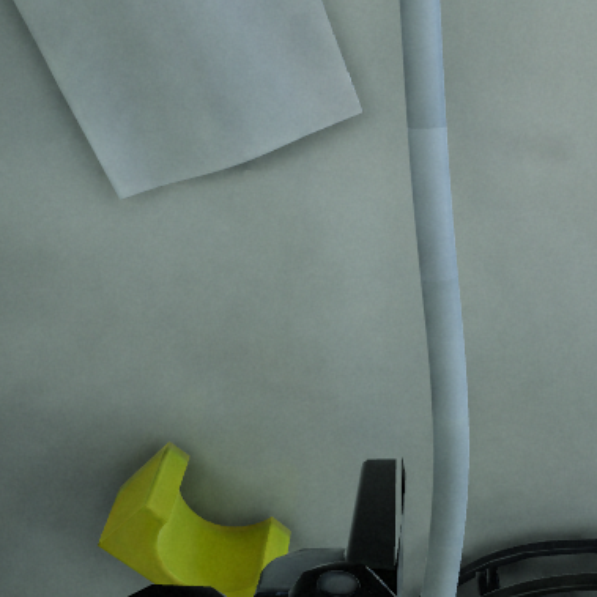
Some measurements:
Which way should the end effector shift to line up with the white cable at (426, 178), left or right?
Left!
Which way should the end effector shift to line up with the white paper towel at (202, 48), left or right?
Left!
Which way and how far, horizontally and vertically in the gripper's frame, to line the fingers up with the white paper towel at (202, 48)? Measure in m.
The gripper should go 0.094 m left and 0.088 m up.
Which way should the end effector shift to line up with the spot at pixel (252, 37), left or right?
Left!
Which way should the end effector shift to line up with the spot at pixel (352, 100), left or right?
Left!
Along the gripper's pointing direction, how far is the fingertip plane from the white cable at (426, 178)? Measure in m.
0.043 m or so.
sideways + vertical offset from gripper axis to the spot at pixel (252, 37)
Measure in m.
The alignment correction needed for the spot at pixel (252, 37) in gripper coordinates is 0.079 m left and 0.091 m up.
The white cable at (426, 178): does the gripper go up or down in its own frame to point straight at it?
For pointing at the white cable at (426, 178), the required vertical shift in the gripper's frame is up.
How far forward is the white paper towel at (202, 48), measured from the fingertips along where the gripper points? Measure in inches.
4.0 in or so.
